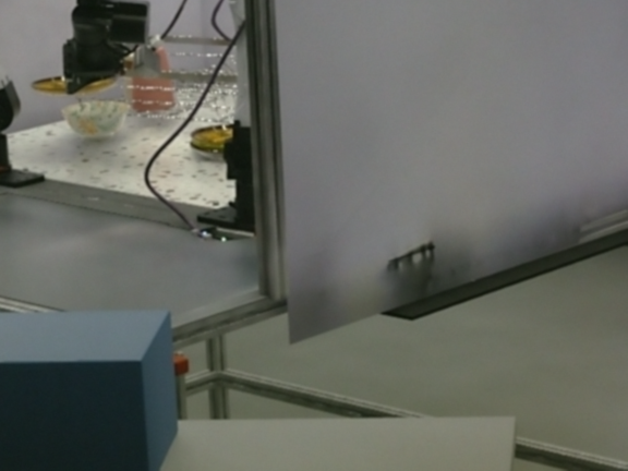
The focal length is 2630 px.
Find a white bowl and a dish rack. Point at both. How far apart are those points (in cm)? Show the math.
White bowl: at (103, 120), depth: about 456.1 cm
Dish rack: at (195, 74), depth: about 455.3 cm
Offset across the image: about 17.9 cm
Depth offset = 456.1 - 455.3 = 0.8 cm
Straight-line distance = sqrt(offset across the image^2 + depth offset^2) = sqrt(17.9^2 + 0.8^2) = 17.9 cm
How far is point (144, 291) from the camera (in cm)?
358.3
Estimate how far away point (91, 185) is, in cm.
425.9
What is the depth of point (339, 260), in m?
3.61
